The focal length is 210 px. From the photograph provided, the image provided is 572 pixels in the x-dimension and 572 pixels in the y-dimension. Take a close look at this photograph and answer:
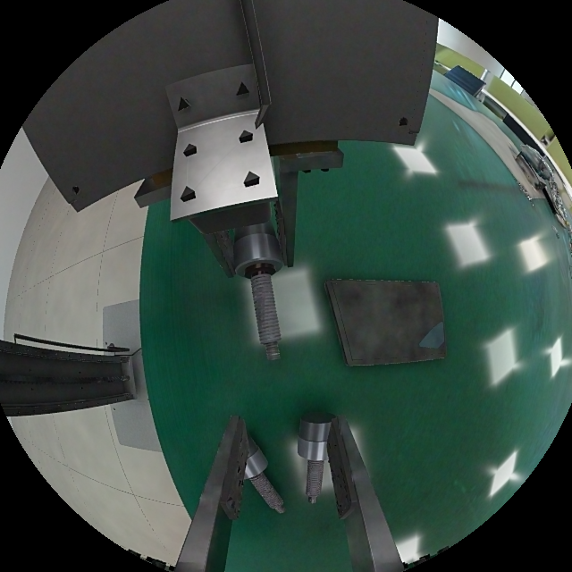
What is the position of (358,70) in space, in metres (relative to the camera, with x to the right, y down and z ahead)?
(0.023, -0.069, 0.040)

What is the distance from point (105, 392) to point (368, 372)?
66.6cm

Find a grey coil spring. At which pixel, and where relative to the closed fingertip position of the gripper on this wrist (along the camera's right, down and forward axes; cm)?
(257, 282), offset (-1.8, -7.3, 4.5)

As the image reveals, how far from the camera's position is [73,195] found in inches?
2.07

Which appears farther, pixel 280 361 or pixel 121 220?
pixel 121 220

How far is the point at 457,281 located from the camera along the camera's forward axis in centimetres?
19.6

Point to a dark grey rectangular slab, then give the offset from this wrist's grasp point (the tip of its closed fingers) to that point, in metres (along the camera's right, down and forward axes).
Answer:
[404,312], offset (0.109, -0.047, 0.091)

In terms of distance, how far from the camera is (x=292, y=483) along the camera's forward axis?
0.138m

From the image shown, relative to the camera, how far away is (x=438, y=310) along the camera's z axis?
17.5 cm

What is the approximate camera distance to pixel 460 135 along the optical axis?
1.020ft

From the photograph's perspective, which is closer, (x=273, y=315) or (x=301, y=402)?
(x=273, y=315)

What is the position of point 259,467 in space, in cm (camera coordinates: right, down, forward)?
(-2.1, 14.2, 12.3)

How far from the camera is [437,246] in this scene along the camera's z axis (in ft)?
0.685

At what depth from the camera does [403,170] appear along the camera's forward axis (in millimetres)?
247

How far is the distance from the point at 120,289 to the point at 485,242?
1.472 m

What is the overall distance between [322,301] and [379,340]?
6.3cm

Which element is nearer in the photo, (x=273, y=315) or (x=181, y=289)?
(x=273, y=315)

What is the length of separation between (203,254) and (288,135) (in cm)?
17.0

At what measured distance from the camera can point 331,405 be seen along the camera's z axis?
0.163m
